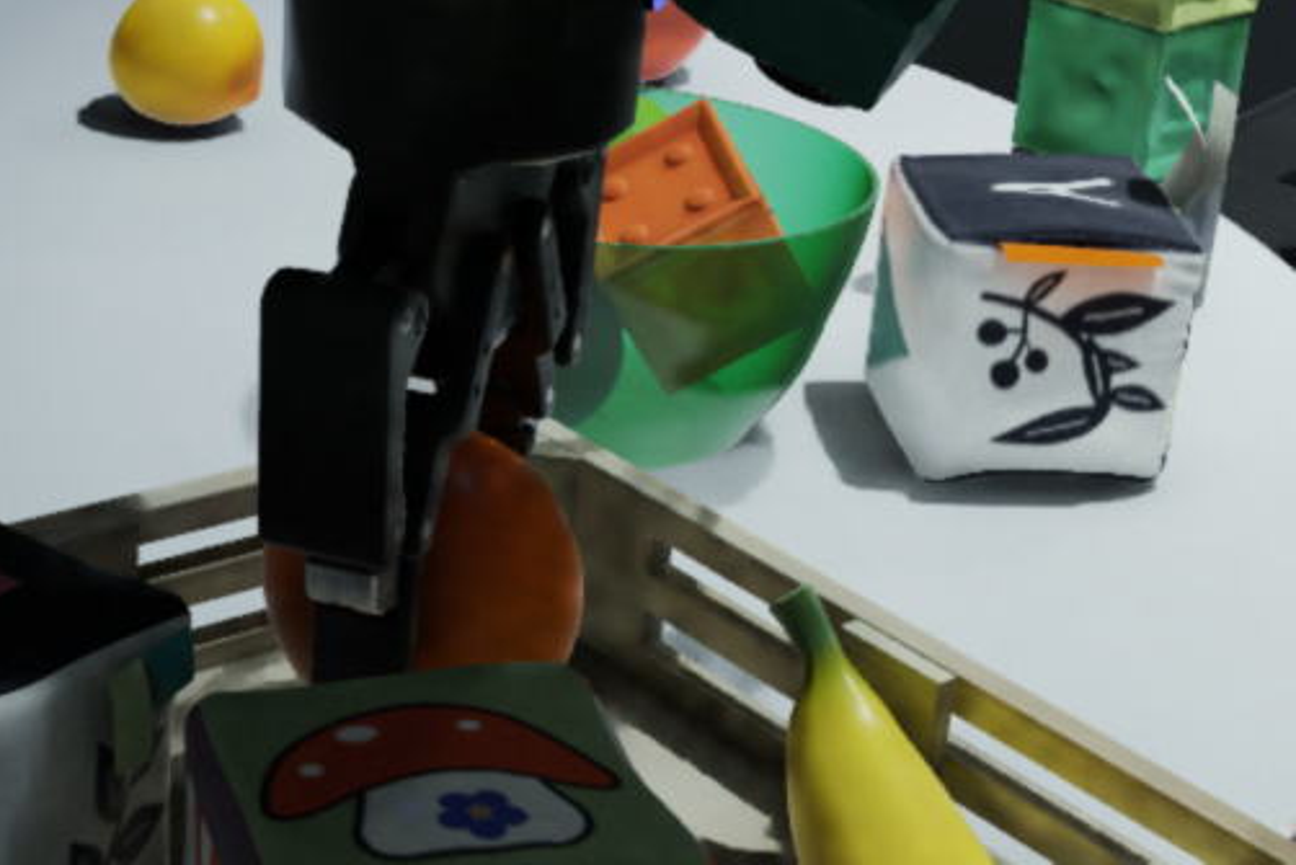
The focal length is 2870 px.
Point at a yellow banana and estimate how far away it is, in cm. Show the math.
Pixel: (860, 773)
Edges: (787, 796), (898, 724)
Size in the image = sqrt((898 - 787)**2 + (796 - 724)**2) = 132 px
Actual size ~ 2.9 cm
Distance from the camera = focal length * actual size / size in the image = 2870 * 2.9 / 132 = 63.1 cm
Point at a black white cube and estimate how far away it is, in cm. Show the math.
Pixel: (1054, 287)
Edges: (875, 259), (1194, 295)
Size in the image = sqrt((1194 - 875)**2 + (295 - 259)**2) = 321 px
Actual size ~ 10.0 cm
Distance from the camera = focal length * actual size / size in the image = 2870 * 10.0 / 321 = 89.4 cm
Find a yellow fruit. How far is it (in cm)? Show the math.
Pixel: (205, 78)
Edges: (108, 50), (265, 50)
Size in the image = 265 - 108 = 157 px
Actual size ~ 6.0 cm
Distance from the camera = focal length * actual size / size in the image = 2870 * 6.0 / 157 = 109.7 cm
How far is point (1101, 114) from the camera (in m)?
0.963
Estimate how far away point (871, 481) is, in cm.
85.0
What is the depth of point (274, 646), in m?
0.712
